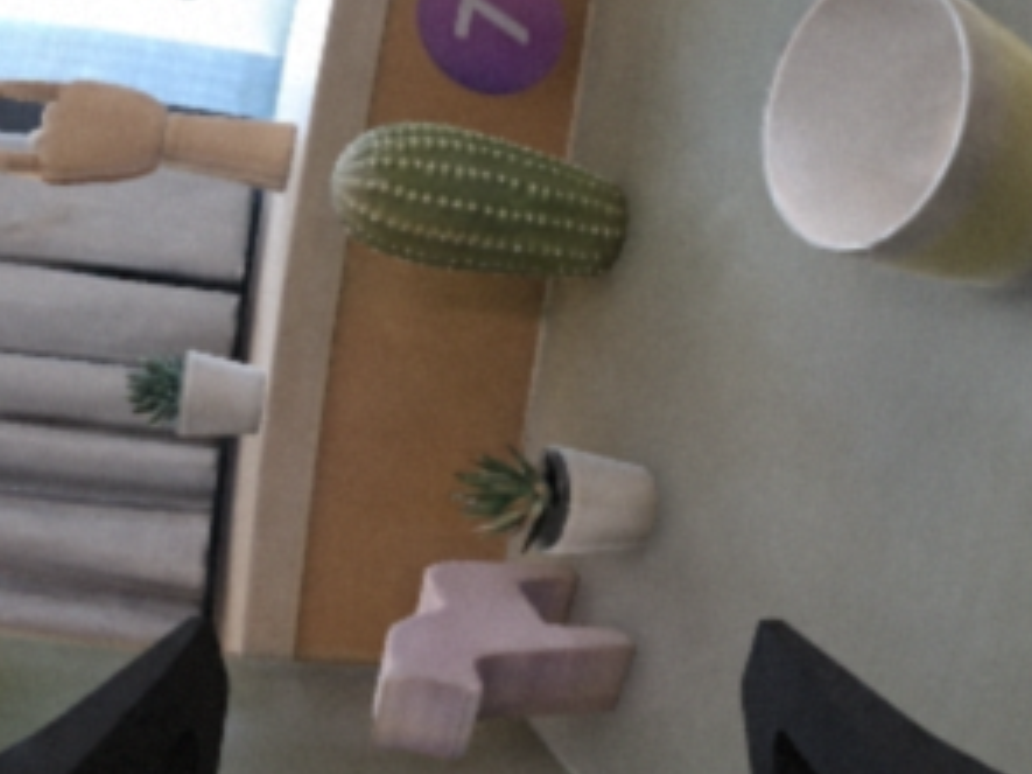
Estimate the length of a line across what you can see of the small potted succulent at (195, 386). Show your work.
Physical span ≈ 5.7 cm
Opposite edges: (188, 433), (200, 354)
Span in pixels = √((200 - 188)² + (433 - 354)²) = 80 px
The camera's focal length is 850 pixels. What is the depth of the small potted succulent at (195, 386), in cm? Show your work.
Depth = focal length · physical span / span in pixels = 850 · 5.7 / 80 = 60.6 cm
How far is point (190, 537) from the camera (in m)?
0.786
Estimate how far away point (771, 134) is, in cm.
27.2
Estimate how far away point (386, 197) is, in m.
0.482
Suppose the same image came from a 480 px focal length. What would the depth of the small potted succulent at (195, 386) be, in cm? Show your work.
Depth = focal length · physical span / span in pixels = 480 · 5.7 / 80 = 34.2 cm
